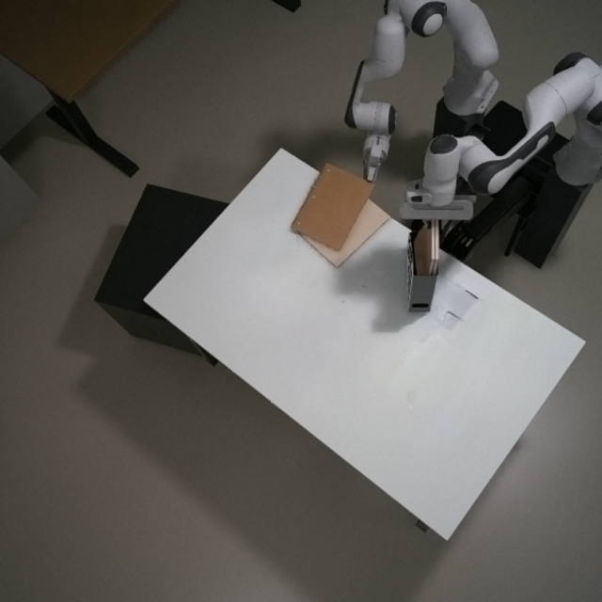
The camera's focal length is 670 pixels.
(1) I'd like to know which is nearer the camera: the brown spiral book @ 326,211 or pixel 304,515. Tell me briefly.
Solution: Closer: the brown spiral book @ 326,211
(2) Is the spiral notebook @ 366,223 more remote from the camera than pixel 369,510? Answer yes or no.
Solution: No
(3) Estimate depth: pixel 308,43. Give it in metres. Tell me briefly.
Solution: Approximately 3.62 meters.
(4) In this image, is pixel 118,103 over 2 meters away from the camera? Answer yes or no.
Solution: Yes
